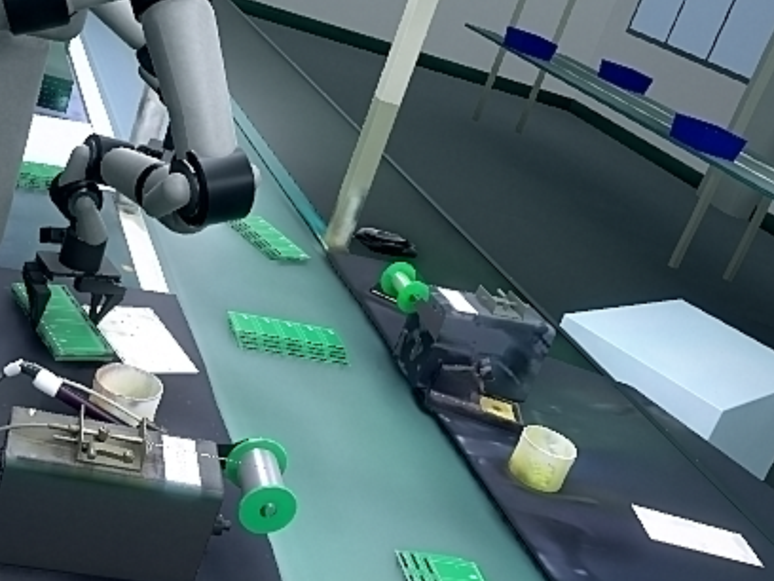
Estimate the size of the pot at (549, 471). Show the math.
Physical span ≈ 7.9 cm
Edges: (517, 446), (567, 471)
Apparent span = √((567 - 517)² + (471 - 446)²) = 56 px
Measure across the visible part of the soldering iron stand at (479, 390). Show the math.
Physical span ≈ 9.9 cm
Edges: (470, 419), (489, 360)
Apparent span = √((489 - 470)² + (419 - 360)²) = 62 px
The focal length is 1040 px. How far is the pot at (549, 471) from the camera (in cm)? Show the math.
Distance from the camera = focal length × physical span / apparent span = 1040 × 7.9 / 56 = 146.7 cm
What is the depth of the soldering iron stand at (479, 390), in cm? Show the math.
Distance from the camera = focal length × physical span / apparent span = 1040 × 9.9 / 62 = 166.1 cm
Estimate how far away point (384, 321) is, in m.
1.90
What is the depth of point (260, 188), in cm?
242.5
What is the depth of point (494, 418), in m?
1.64
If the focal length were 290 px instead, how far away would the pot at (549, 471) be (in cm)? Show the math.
Distance from the camera = focal length × physical span / apparent span = 290 × 7.9 / 56 = 40.9 cm
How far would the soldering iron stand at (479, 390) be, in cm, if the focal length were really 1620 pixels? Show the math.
Distance from the camera = focal length × physical span / apparent span = 1620 × 9.9 / 62 = 258.7 cm
